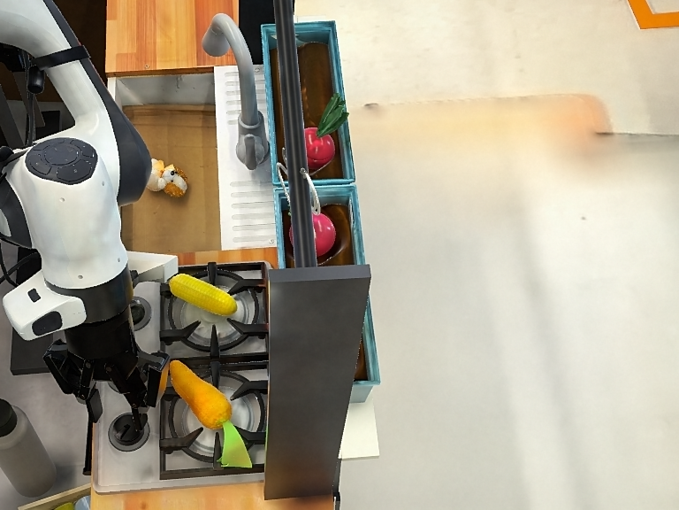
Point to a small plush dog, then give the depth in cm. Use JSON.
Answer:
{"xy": [174, 181], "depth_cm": 148.8}

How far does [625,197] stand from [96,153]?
1406 millimetres

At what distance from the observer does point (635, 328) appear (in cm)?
195.7

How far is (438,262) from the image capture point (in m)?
2.020

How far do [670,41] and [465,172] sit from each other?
2.109 feet

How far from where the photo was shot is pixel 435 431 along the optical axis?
182.8 cm

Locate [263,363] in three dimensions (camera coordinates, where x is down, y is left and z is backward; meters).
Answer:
(0.132, 0.092, -1.238)

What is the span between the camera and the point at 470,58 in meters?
2.316

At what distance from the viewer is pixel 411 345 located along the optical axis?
1919 millimetres

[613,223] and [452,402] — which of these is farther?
[613,223]

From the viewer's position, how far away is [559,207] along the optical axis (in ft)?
6.898

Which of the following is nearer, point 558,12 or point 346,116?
point 346,116

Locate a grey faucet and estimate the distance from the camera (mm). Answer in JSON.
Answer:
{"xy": [228, 34], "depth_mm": 1267}

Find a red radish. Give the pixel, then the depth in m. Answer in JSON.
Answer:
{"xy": [319, 144], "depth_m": 1.244}

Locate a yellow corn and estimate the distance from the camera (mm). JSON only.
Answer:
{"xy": [183, 284], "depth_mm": 1251}

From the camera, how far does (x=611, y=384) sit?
6.204 ft

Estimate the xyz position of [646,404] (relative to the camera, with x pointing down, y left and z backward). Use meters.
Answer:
(0.275, -0.567, -1.872)

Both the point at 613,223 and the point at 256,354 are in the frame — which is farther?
the point at 613,223

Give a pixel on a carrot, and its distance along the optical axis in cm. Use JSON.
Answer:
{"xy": [212, 408], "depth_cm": 116.0}

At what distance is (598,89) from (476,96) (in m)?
0.279

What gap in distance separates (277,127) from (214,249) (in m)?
0.249

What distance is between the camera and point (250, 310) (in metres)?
1.290
